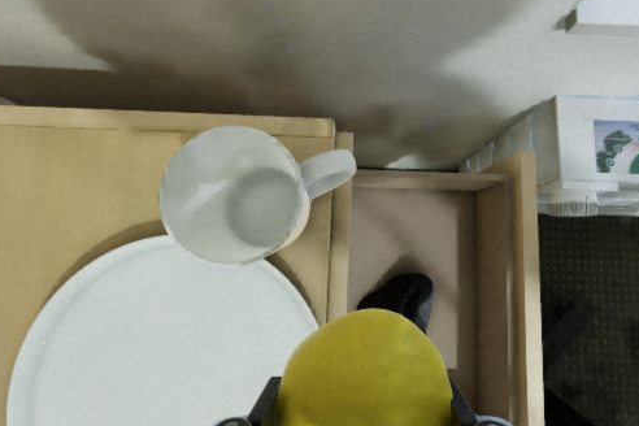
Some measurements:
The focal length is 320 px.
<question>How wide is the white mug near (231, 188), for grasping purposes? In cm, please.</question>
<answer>9.9 centimeters</answer>
